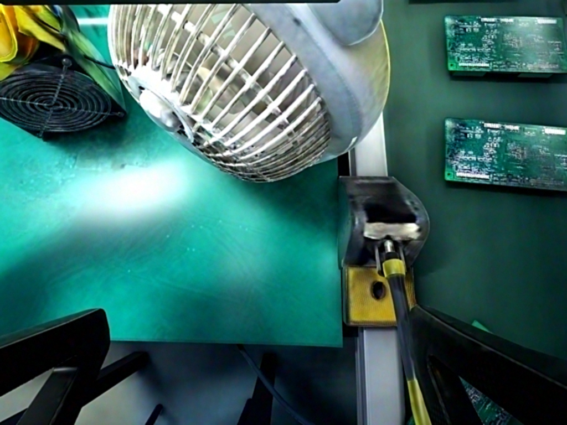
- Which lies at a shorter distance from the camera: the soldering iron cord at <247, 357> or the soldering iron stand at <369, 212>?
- the soldering iron stand
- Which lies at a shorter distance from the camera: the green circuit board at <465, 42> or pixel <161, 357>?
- the green circuit board at <465, 42>
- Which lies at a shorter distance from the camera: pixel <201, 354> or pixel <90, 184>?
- pixel <90, 184>
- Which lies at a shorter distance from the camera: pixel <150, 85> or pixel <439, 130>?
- pixel <150, 85>
